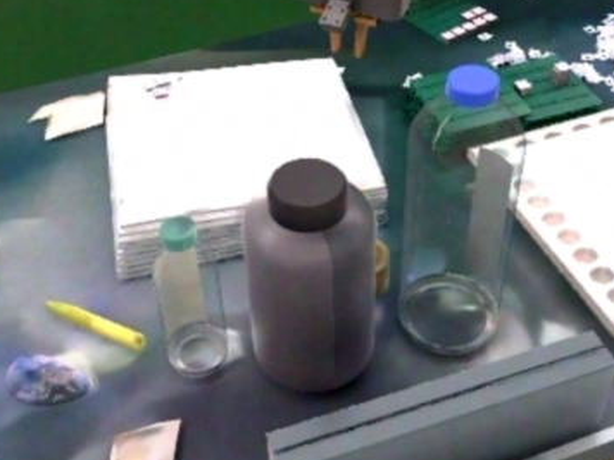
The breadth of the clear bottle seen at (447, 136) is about 95 mm.
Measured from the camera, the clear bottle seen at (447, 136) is 735 mm away.
